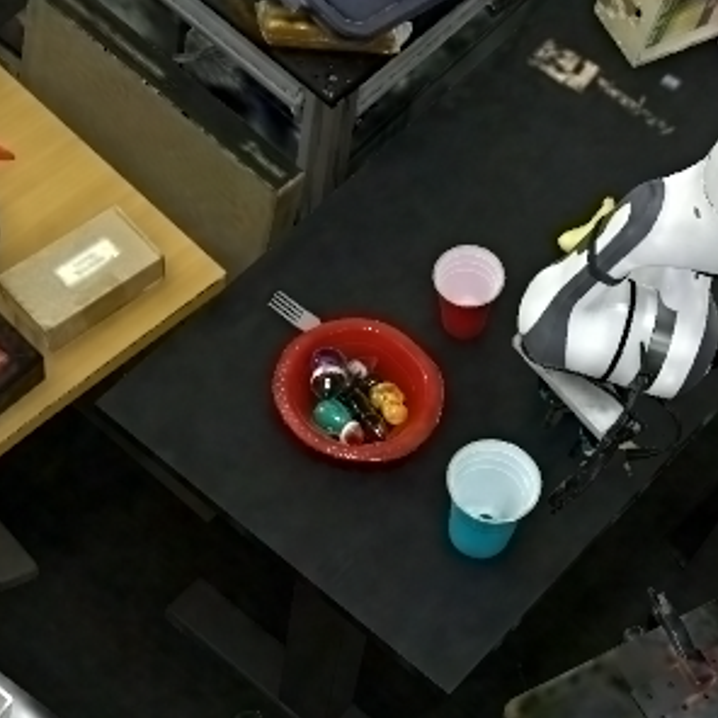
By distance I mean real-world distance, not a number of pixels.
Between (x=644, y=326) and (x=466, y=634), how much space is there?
453 mm

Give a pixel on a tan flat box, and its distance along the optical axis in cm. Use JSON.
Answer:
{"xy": [81, 270], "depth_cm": 246.7}

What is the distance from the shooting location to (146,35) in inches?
120.66

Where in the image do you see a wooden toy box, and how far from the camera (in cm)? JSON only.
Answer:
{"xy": [680, 10], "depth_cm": 272.7}

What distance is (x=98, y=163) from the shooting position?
2.597 meters

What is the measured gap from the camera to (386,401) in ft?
8.077

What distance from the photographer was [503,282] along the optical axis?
2476 mm

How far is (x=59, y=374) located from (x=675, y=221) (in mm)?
800

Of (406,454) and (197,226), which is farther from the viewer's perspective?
(197,226)

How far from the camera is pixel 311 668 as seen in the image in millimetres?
2897

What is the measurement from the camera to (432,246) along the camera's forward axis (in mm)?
2614

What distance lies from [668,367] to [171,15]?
3.737ft

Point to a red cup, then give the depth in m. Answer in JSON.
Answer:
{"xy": [466, 285], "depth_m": 2.548}

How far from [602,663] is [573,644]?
3.388 ft

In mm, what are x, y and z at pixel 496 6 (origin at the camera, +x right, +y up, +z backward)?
(170, 437, -2830)

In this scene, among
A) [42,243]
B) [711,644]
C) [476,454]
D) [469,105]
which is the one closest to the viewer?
[711,644]

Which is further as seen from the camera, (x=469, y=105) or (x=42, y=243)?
(x=469, y=105)

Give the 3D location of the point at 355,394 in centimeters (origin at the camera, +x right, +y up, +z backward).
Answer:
(-0.4, -3.8, -246.4)

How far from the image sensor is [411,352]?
248.0 centimetres

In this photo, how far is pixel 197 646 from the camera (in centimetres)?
311.9
